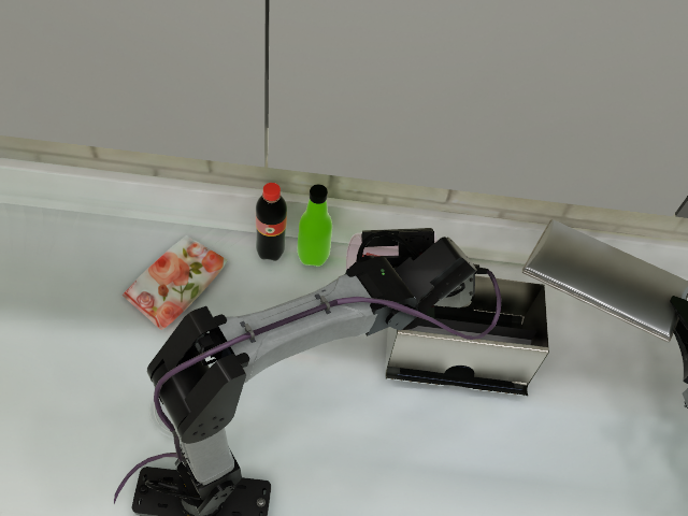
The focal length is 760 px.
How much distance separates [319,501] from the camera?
3.855ft

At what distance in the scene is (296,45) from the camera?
611mm

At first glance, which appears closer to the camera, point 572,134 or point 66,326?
point 572,134

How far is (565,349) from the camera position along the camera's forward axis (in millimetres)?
1364

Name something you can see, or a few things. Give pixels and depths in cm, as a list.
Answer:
- cola bottle (269,220): 130.1 cm
- flat floral packet (161,295): 132.9 cm
- green soda bottle (315,227): 131.1 cm

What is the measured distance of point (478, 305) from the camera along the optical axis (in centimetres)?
133.2

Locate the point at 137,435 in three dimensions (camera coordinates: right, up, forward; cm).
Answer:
(-32.9, -28.3, 120.7)

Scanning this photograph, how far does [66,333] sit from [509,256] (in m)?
0.817

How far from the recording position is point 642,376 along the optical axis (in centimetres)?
134.7

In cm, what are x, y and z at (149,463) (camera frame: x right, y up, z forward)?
(-30.2, -32.1, 118.4)

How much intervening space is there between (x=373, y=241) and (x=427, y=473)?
1.338ft

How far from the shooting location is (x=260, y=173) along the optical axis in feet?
4.419

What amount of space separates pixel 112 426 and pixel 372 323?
21.93 inches

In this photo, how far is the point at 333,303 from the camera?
0.844 metres

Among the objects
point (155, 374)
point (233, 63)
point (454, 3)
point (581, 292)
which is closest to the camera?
point (454, 3)

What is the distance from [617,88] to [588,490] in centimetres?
80.9

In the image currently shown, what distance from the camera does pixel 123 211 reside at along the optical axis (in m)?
1.438

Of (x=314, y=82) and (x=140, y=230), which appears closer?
(x=314, y=82)
